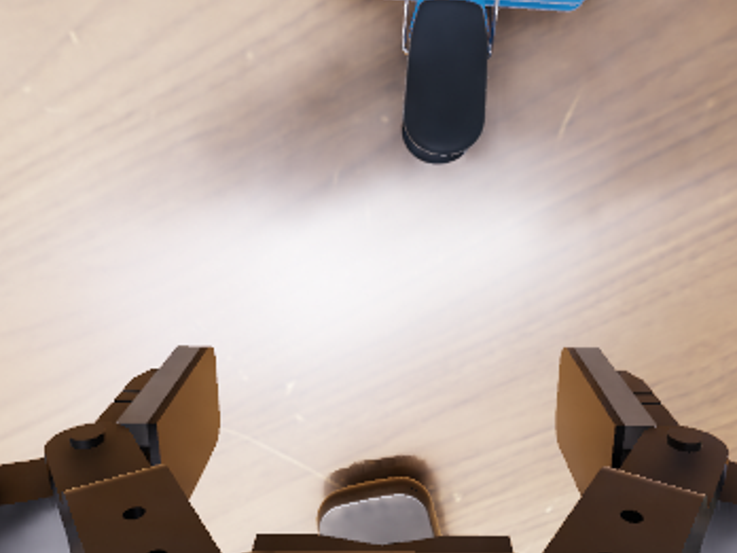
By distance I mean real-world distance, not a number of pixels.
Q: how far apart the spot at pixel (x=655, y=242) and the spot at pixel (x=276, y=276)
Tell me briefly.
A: roughly 12.4 cm
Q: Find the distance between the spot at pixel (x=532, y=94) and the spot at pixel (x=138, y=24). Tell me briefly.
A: 12.0 cm
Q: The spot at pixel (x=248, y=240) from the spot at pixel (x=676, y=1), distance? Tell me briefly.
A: Best guess: 14.8 cm.
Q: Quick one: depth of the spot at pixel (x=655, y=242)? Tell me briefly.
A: 23.2 cm from the camera.
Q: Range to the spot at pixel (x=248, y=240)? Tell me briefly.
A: Roughly 23.8 cm.
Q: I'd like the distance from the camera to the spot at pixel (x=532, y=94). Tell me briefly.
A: About 22.1 cm.
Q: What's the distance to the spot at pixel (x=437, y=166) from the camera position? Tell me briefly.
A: The camera is 22.8 cm from the spot at pixel (x=437, y=166).
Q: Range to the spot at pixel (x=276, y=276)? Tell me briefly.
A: Depth: 24.1 cm.
